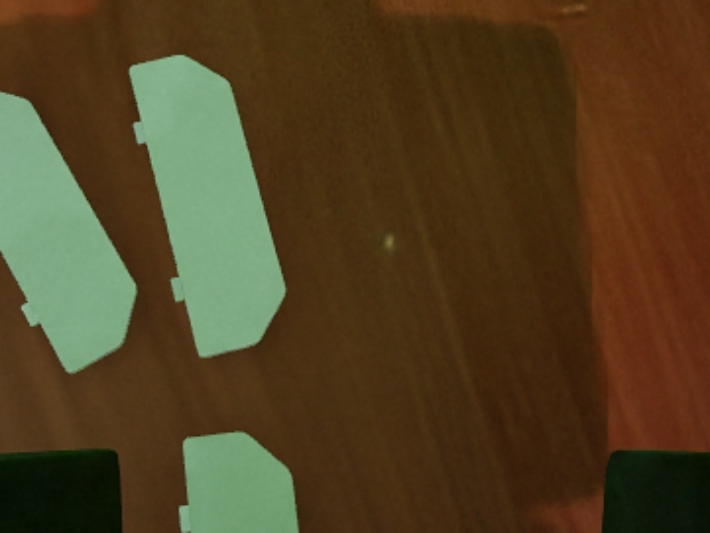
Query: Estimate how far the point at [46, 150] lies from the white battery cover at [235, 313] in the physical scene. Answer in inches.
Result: 1.7 inches.
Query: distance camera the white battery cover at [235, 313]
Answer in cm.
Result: 17.5 centimeters.
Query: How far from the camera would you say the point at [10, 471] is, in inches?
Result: 2.0 inches.
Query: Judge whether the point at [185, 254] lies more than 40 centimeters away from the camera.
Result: No.
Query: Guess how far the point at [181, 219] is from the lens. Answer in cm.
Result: 17.9 centimeters.
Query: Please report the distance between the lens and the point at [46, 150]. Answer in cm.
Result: 18.1 centimeters.
